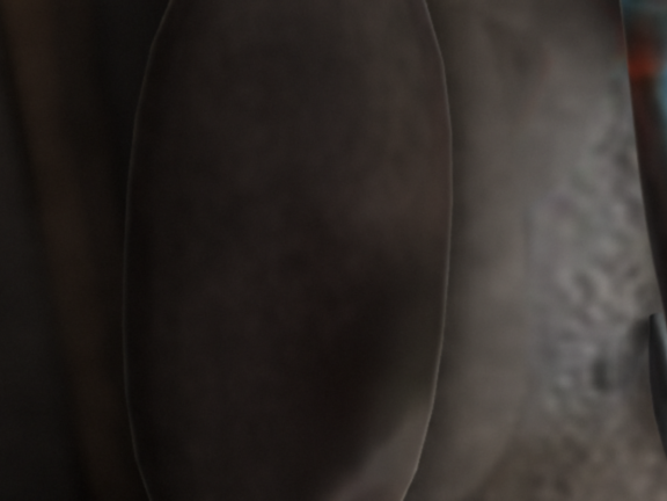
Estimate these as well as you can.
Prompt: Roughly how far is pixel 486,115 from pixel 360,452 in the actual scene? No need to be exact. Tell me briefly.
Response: ~7 centimeters

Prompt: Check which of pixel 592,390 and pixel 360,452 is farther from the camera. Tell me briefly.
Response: The farther one is pixel 592,390.

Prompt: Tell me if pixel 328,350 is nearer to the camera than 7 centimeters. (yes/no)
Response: no

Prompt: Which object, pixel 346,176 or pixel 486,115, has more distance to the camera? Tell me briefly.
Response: Pixel 486,115 is farther.

